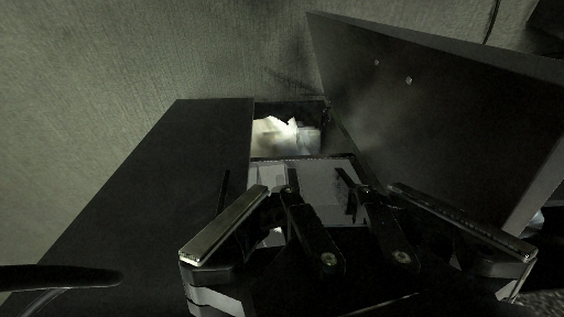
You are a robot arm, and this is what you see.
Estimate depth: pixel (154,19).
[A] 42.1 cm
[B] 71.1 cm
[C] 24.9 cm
[B] 71.1 cm
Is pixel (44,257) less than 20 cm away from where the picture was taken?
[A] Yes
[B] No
[B] No
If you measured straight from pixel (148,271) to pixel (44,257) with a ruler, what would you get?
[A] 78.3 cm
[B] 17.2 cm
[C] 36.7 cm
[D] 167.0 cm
[B] 17.2 cm
